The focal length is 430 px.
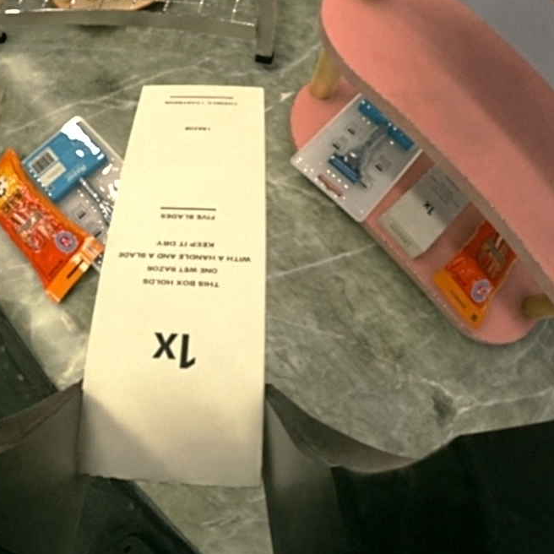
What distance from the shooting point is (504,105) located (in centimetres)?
32.0

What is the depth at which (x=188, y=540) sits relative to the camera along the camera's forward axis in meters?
0.38

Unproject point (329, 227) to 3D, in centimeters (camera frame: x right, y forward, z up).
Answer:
(5.9, 47.7, 5.5)

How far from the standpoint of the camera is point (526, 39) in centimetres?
47.3

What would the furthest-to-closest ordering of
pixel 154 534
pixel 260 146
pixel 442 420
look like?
pixel 442 420, pixel 154 534, pixel 260 146

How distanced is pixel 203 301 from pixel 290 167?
0.38 m

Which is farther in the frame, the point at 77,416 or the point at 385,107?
the point at 385,107

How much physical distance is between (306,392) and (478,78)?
344 mm

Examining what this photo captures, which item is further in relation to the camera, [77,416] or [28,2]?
[28,2]

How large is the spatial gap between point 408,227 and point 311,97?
19.3 centimetres

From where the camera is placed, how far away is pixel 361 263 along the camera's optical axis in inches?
18.67

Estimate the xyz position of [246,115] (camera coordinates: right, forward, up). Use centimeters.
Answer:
(-1.2, 17.5, 6.9)

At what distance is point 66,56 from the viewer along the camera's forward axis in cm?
47.9

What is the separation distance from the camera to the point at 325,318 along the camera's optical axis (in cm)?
45.5

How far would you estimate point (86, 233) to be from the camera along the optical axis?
1.359ft

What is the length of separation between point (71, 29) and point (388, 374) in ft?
2.00

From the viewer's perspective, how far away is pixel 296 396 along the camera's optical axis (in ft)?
1.42
